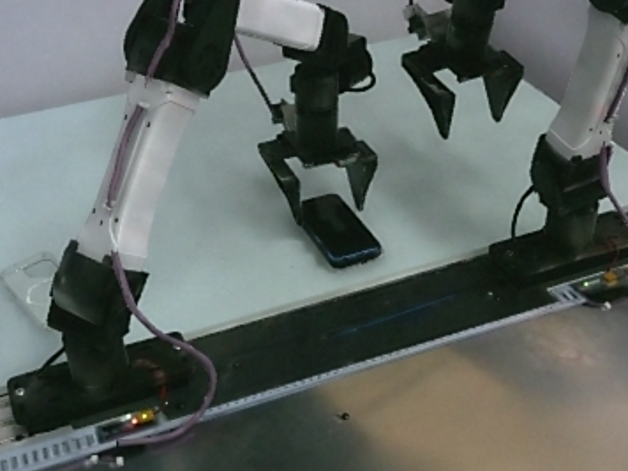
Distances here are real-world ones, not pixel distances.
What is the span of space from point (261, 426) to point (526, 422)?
0.936 ft

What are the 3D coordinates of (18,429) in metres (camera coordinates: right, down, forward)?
(-0.322, 0.212, 0.969)

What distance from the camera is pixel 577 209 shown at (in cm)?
110.8

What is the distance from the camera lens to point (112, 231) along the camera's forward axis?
3.000 feet

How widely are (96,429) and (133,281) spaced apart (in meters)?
0.170

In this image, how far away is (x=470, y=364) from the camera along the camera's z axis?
1026 millimetres

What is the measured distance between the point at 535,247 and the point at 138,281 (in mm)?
516

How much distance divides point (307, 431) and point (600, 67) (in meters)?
0.510

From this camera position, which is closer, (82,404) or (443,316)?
(82,404)

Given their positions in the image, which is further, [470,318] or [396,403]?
[470,318]

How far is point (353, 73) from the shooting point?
3.920ft

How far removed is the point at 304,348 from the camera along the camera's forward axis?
3.463 feet

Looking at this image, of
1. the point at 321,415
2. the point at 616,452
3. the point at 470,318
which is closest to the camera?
the point at 616,452

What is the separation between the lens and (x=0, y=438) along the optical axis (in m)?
0.959

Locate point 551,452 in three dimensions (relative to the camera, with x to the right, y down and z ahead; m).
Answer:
(0.246, 0.225, 0.914)

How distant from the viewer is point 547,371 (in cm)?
101.2

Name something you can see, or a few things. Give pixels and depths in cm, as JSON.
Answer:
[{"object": "black phone", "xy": [343, 221], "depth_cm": 123.0}]

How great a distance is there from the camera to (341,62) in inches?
44.89
